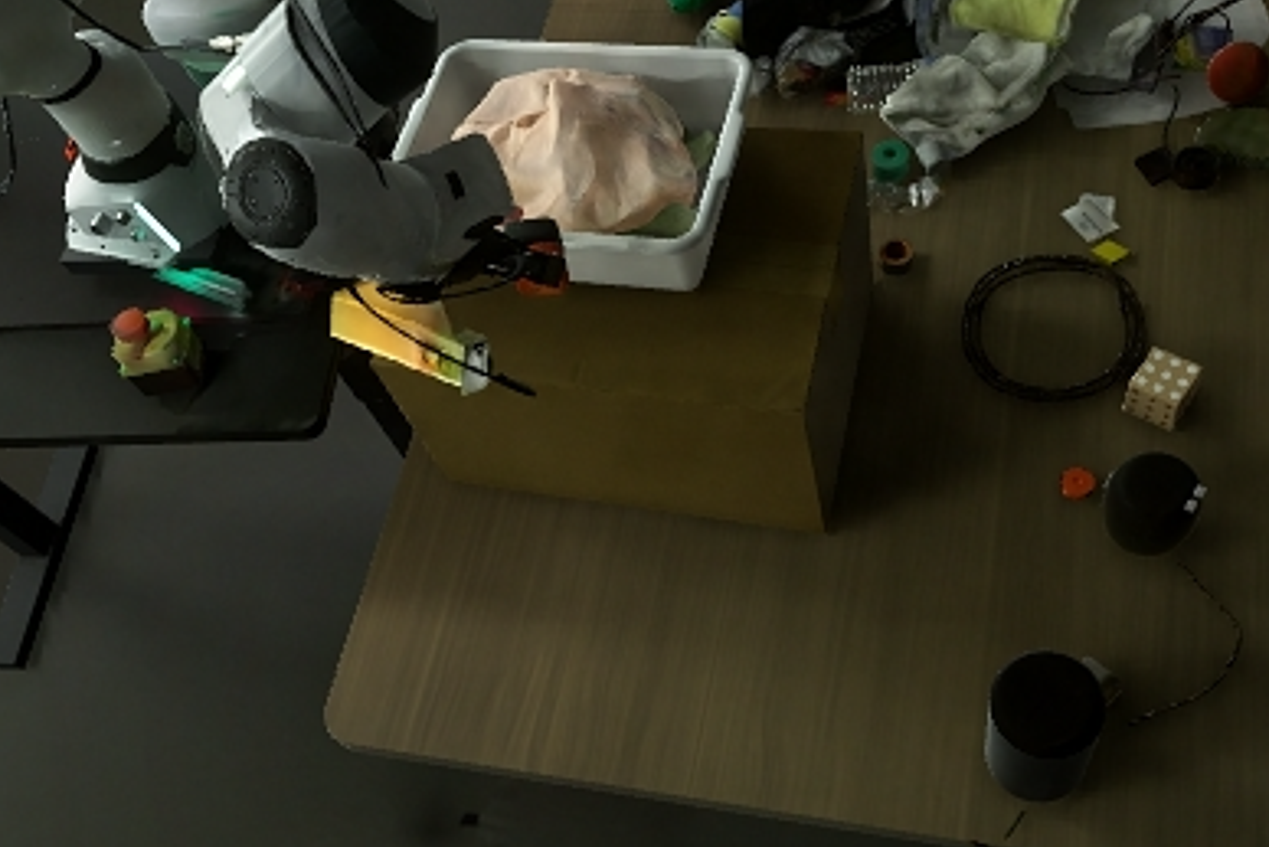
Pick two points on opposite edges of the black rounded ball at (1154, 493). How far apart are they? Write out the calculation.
Real size ≈ 10.7 cm
Edge pixels: (1154, 452), (1154, 555)
Size in pixels = 555 - 452 = 103 px
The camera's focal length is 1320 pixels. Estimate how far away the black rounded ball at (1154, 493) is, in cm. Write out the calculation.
Depth = focal length × real size / size in pixels = 1320 × 10.7 / 103 = 137.1 cm
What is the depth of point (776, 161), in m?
1.420
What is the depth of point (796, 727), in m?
1.395
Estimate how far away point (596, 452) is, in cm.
145.9
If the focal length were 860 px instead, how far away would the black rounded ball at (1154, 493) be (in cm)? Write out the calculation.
Depth = focal length × real size / size in pixels = 860 × 10.7 / 103 = 89.3 cm
